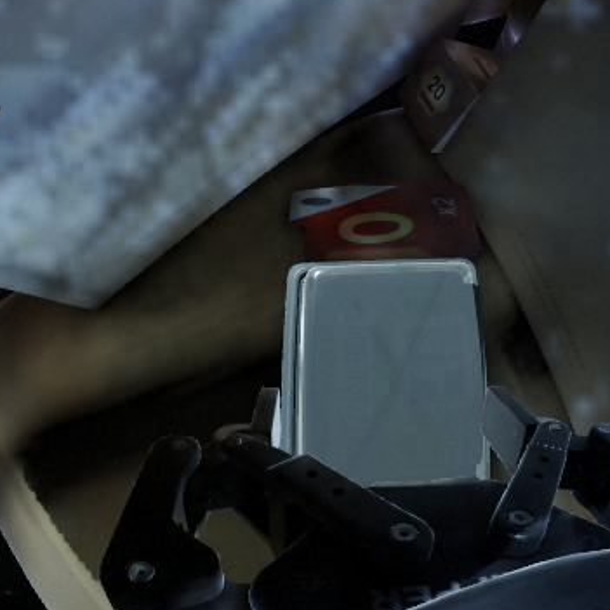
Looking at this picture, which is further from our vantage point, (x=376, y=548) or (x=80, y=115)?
(x=80, y=115)

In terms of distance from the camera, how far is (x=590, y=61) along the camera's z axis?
0.118 metres

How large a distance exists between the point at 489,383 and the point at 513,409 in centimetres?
6.6

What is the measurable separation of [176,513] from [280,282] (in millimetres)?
145

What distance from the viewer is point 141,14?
0.263 feet

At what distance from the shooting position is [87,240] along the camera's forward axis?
6.16 inches

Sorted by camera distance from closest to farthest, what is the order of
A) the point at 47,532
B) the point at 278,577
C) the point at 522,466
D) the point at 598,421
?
the point at 278,577, the point at 522,466, the point at 598,421, the point at 47,532

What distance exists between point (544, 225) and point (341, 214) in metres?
0.112

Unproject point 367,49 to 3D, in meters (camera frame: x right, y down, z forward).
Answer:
(0.031, -0.133, 0.177)

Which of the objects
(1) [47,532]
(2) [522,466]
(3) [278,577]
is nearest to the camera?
(3) [278,577]

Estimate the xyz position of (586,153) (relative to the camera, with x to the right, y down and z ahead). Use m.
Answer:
(0.128, -0.070, 0.142)

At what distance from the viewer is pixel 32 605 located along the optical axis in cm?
39.0

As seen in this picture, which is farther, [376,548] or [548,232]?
[548,232]

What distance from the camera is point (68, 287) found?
17.5 centimetres

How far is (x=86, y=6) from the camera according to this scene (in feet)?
0.217

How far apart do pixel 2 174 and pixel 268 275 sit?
143 millimetres

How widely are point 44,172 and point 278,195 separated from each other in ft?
0.488

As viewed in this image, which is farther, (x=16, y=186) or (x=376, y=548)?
(x=16, y=186)

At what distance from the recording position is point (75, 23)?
68 mm

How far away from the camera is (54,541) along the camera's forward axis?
0.633 feet

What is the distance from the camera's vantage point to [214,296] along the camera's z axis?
21.2 cm

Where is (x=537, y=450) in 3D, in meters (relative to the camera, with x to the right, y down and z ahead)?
(0.062, 0.039, 0.089)

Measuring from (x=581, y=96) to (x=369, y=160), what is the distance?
129 millimetres
